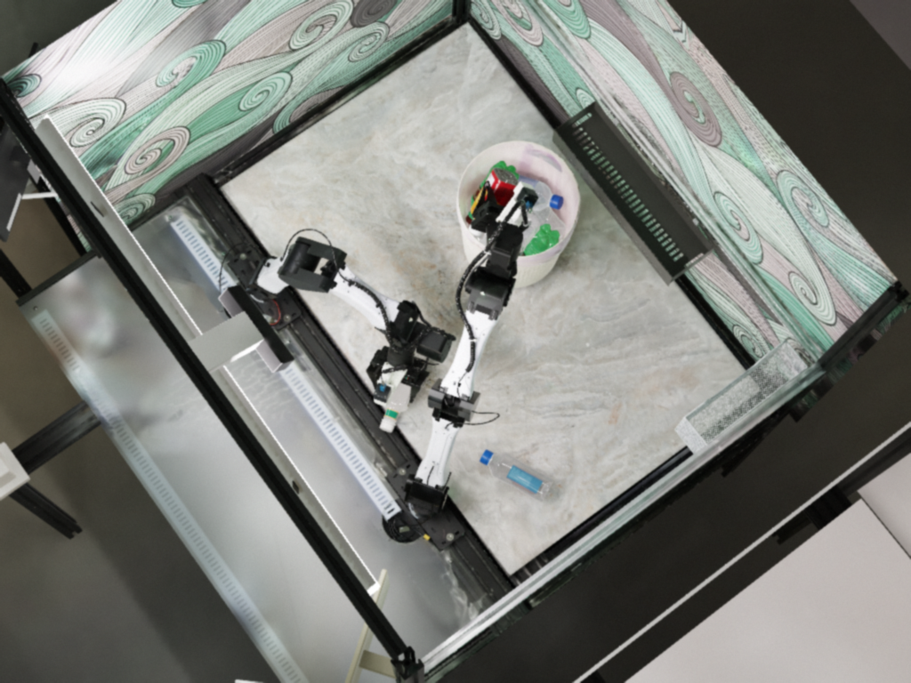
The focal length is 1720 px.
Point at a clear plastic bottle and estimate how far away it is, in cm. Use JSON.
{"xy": [524, 481], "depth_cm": 369.8}
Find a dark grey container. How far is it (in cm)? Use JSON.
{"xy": [599, 129], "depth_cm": 359.2}
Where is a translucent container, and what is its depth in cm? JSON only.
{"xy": [687, 418], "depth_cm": 336.4}
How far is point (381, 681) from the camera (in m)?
3.637
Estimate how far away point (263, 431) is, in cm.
285.8
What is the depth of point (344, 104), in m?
3.972
